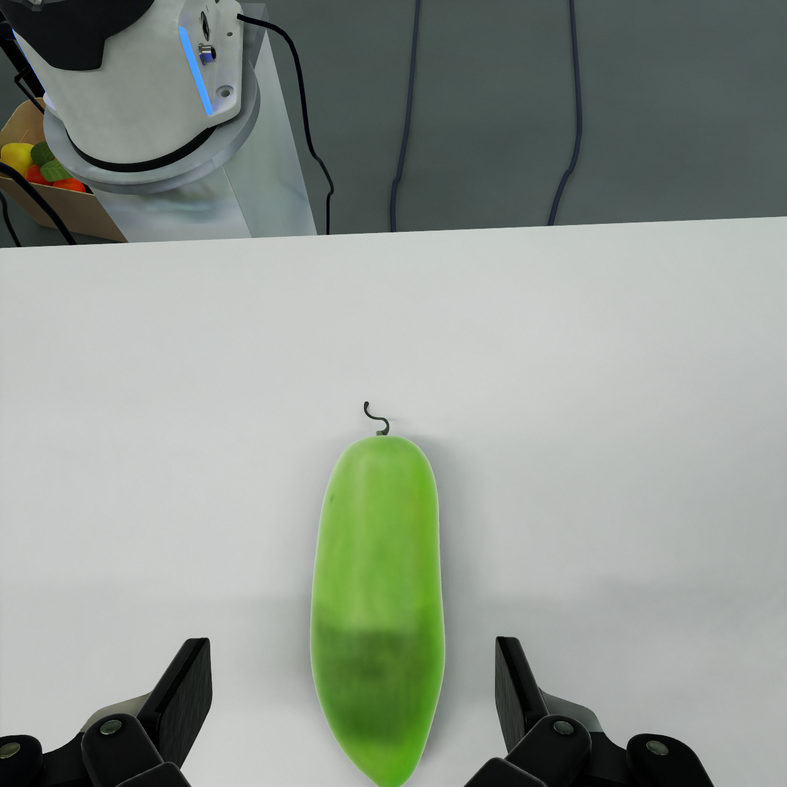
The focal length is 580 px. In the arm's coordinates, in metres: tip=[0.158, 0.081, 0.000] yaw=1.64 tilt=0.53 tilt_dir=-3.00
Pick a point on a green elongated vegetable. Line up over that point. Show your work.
Green elongated vegetable: pixel (388, 733)
Spot straight below the gripper: (360, 644)
Offset right in the image ≈ 0.009 m
Offset up in the image ≈ -0.028 m
Image right, in the arm's axes = (cos(yaw), sin(yaw)) = (cos(1.64), sin(1.64)) = (-0.069, 0.998)
Image up, in the arm's axes = (-sin(yaw), cos(yaw)) = (-0.998, -0.069)
Move = offset right × image right + offset up × image up = 0.009 × (-0.069, 0.998) + (-0.028) × (-0.998, -0.069) = (0.027, 0.011) m
New position = tip + move = (0.158, 0.081) + (0.027, 0.011) = (0.185, 0.092) m
Length of the move = √(0.027² + 0.011²) = 0.029 m
Already lined up (within 0.02 m)? 0.029 ≥ 0.02, so no
